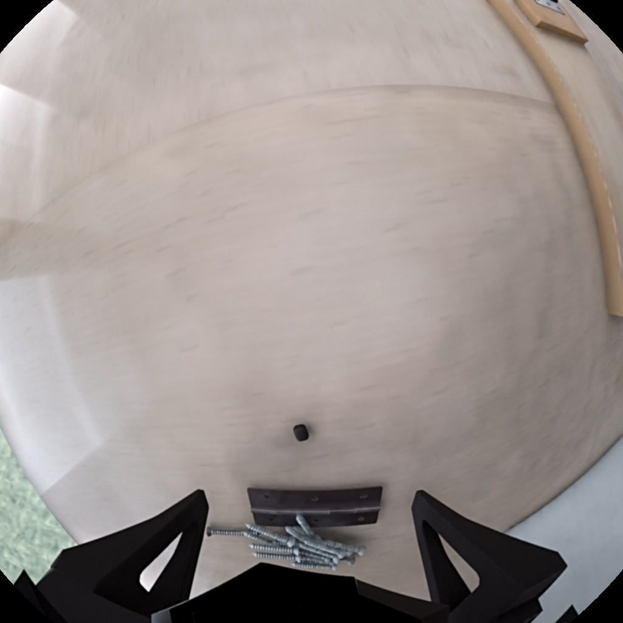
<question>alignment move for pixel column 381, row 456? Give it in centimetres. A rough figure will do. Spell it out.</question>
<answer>four centimetres right, one centimetre up</answer>
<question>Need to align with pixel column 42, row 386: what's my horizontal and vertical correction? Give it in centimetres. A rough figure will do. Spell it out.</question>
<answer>eighteen centimetres left, three centimetres up</answer>
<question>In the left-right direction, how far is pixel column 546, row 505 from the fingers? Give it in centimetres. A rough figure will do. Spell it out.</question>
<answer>twenty centimetres right</answer>
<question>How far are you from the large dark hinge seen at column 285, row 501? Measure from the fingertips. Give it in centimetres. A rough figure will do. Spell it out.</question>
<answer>three centimetres</answer>
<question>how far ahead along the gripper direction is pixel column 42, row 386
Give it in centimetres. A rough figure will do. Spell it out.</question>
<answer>two centimetres</answer>
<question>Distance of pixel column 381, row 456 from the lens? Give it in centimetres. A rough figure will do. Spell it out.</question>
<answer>twelve centimetres</answer>
